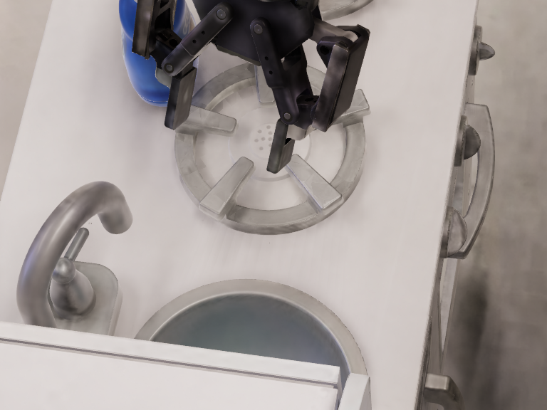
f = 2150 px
**what is distance of the faucet handle @ x=66, y=290 to the camera
[feet]**
I'd estimate 4.5ft.

**Estimate the distance from the camera to the grey faucet @ x=114, y=199. [feet]**
Roughly 4.3ft from the viewpoint.

**Length of the straight line joining the grey faucet @ x=114, y=199 and the faucet handle @ x=66, y=290? [feet]**
I get 0.3ft.

**Determine whether the spot at pixel x=271, y=374 or the spot at pixel x=386, y=18 is closer to the camera.**
The spot at pixel x=271, y=374, I think.

**how far away is the spot at pixel x=328, y=230 from the camera in this shot
[feet]**
The camera is 4.7ft from the spot at pixel x=328, y=230.

**Compared with the spot at pixel x=241, y=34, is the spot at pixel x=212, y=365 closer to the camera?**
Yes.

**Work out how far the spot at pixel x=350, y=321 is from the camera's viewpoint. [feet]**
I'd say 4.6ft.

**At what distance from the camera does the spot at pixel x=74, y=62 appear? [feet]**
Depth: 5.0ft.

